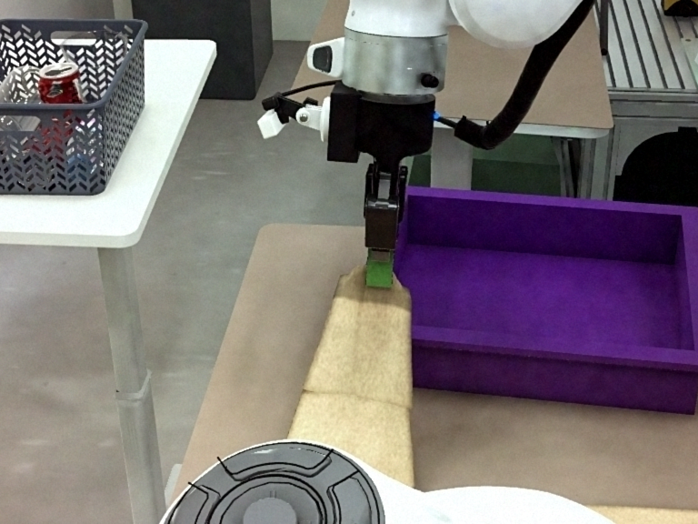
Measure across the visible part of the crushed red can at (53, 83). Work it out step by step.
True span: about 5.0 cm
Opposite edges: (38, 83), (75, 83)
Span in the image = 75 - 38 = 37 px
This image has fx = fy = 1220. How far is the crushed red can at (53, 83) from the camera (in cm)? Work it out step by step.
Distance from the camera = focal length * true span / span in the image = 1220 * 5.0 / 37 = 164.9 cm
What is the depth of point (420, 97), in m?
1.03
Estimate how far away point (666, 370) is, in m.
1.13
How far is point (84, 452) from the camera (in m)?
2.44
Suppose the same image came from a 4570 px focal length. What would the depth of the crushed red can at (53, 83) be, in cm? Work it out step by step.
Distance from the camera = focal length * true span / span in the image = 4570 * 5.0 / 37 = 617.6 cm
